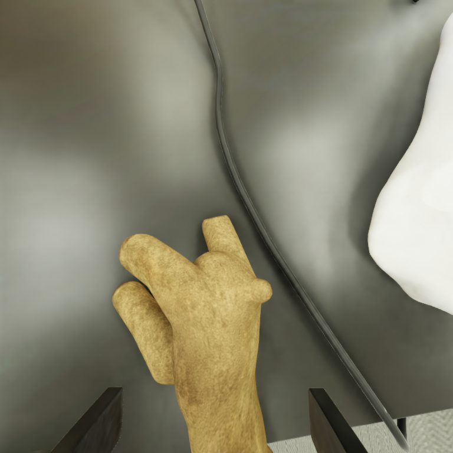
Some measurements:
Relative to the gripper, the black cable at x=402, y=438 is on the right.
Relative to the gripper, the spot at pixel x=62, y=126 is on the left.
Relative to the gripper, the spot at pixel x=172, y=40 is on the left.
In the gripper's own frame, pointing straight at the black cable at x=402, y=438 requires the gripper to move down.
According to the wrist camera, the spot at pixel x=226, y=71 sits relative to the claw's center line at 0.259 m up.
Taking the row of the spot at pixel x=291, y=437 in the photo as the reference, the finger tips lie above it.
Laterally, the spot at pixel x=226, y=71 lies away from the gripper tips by 0.005 m right.
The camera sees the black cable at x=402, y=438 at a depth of 0.153 m.
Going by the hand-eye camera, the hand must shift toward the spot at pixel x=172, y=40 up.
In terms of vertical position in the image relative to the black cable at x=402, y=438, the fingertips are further up.
